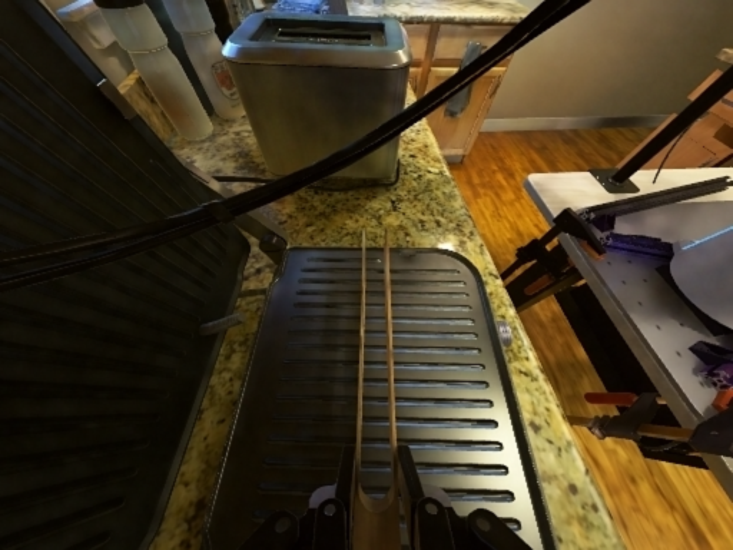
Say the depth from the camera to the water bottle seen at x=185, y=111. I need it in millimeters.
~462 mm
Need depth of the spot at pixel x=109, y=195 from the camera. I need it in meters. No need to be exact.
~0.13 m
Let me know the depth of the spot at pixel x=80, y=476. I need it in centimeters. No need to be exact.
~12 cm
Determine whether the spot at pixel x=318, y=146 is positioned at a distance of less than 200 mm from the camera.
no
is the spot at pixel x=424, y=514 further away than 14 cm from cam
no
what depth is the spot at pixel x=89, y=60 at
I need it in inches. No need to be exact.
~5 in
